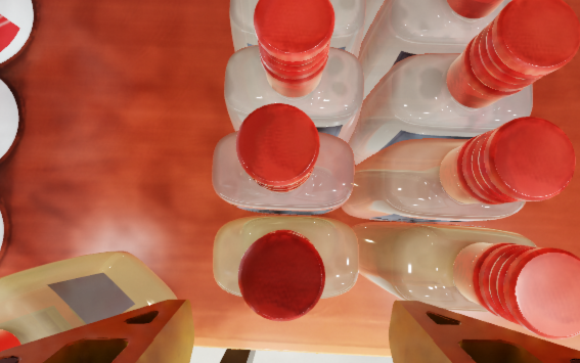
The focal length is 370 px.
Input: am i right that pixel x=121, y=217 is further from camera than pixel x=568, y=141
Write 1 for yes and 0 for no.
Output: 1
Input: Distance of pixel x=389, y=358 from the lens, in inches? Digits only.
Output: 48.3
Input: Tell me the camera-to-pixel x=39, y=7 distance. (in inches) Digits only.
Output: 10.6
